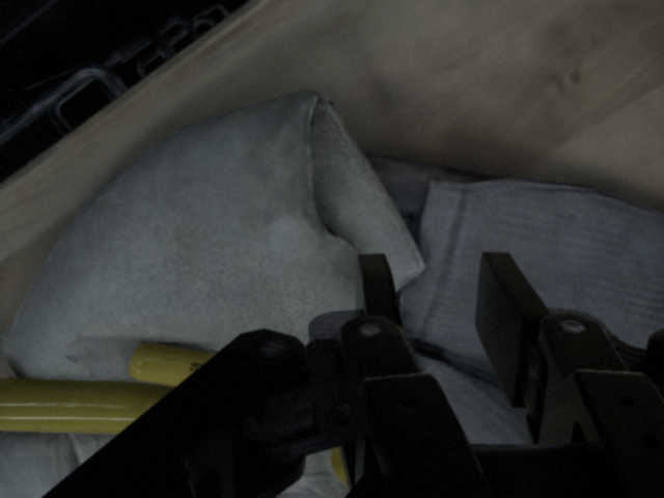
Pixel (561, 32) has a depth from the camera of 243 mm.
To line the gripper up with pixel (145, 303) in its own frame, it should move 88 mm left and 33 mm down.
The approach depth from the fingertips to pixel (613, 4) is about 98 mm.
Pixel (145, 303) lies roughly 110 mm from the fingertips.
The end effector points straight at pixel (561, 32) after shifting 61 mm right and 54 mm up.
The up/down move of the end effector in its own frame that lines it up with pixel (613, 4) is 63 mm up.
